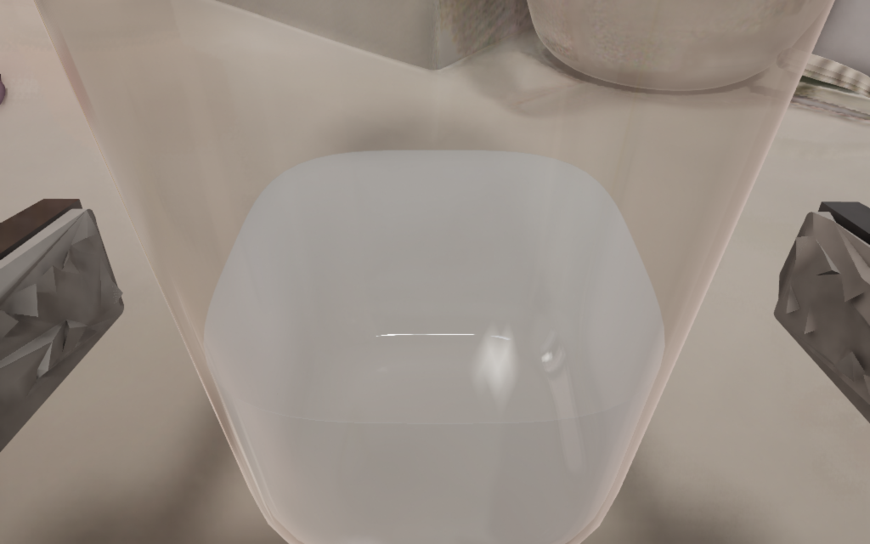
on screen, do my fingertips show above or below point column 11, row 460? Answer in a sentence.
In the photo, the fingertips are above point column 11, row 460.

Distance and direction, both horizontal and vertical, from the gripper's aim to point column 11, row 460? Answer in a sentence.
Lining up the fingers on point column 11, row 460 means moving them 107 mm left and 76 mm down.

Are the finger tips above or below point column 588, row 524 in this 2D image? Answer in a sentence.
The finger tips appear above point column 588, row 524 in the 2D image.

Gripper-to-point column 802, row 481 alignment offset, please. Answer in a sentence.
Aiming the tool tip at point column 802, row 481 without moving forward requires 86 mm right and 77 mm down.

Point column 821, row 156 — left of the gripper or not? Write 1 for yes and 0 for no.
0

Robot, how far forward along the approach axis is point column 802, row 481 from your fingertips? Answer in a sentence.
The forward offset of point column 802, row 481 from the gripper's fingertips along the tool axis is 32 mm.

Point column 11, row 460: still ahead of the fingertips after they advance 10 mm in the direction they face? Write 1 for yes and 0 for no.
1

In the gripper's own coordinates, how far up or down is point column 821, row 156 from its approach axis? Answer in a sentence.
In the tool frame, the vertical correction needed to align with point column 821, row 156 is 47 mm down.

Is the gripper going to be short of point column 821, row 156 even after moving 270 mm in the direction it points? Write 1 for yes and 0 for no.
0

